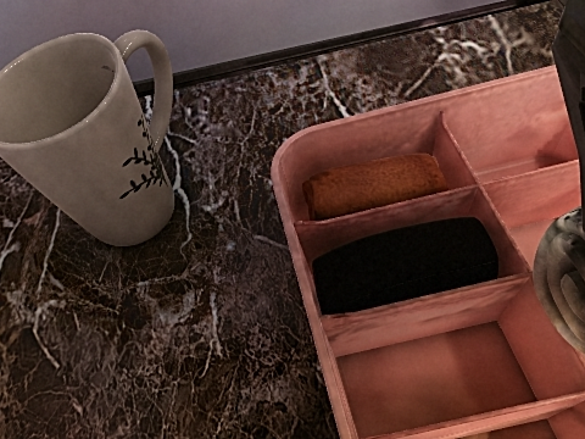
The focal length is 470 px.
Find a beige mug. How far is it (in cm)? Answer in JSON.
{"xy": [85, 161], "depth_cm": 27.9}
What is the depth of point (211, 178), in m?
0.403
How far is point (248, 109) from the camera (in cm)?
44.2
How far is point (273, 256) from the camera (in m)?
0.352
